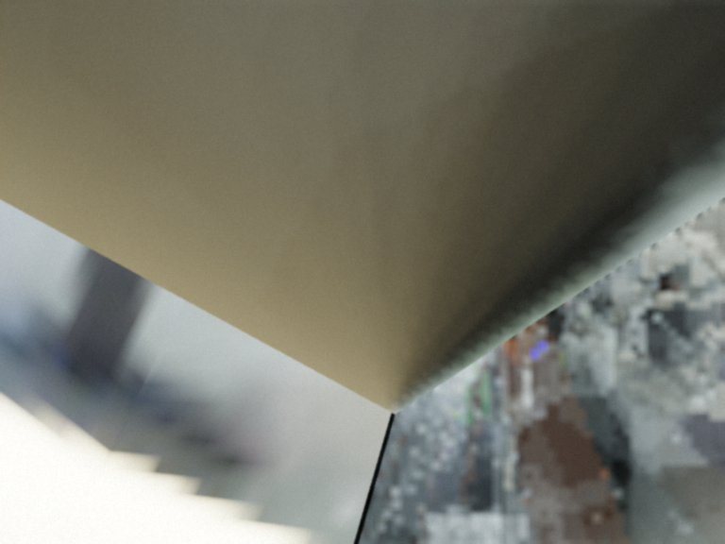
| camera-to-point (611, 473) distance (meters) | 1.45 |
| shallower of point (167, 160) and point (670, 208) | point (670, 208) |
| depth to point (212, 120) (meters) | 1.91 |
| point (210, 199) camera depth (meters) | 2.18 |
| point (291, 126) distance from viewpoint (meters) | 1.84 |
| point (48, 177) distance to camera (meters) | 2.36 |
